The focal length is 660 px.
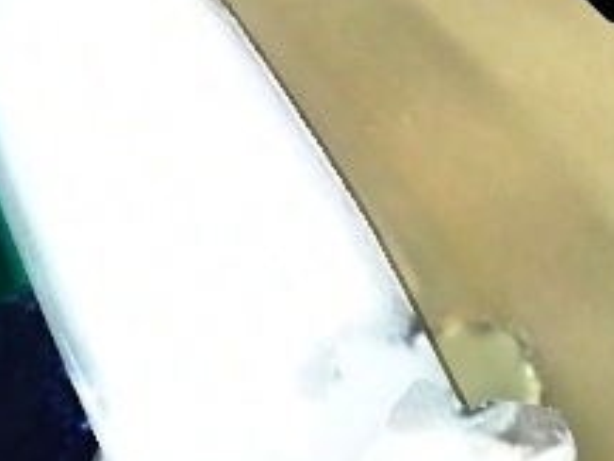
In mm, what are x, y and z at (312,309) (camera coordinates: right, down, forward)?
(1, 15, 126)

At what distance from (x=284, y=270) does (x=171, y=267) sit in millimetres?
22

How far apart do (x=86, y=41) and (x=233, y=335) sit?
77 millimetres

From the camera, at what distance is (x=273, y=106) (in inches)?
5.61

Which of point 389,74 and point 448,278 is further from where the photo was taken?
point 389,74

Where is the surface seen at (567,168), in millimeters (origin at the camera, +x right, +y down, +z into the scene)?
(67, -16, 160)

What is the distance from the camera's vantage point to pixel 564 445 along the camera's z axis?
11.3cm

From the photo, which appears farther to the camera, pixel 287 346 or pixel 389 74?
pixel 389 74

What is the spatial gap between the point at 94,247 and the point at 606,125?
5.57 inches

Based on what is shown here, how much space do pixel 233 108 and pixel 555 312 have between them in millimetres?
83

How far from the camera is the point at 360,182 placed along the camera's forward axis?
13.4 centimetres

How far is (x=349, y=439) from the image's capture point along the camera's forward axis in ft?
0.39

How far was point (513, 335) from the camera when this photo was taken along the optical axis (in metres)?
0.13

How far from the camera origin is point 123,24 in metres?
0.15

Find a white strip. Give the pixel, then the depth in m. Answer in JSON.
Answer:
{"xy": [154, 258], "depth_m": 0.123}

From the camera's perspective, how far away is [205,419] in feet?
0.37

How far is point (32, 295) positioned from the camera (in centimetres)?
13.3
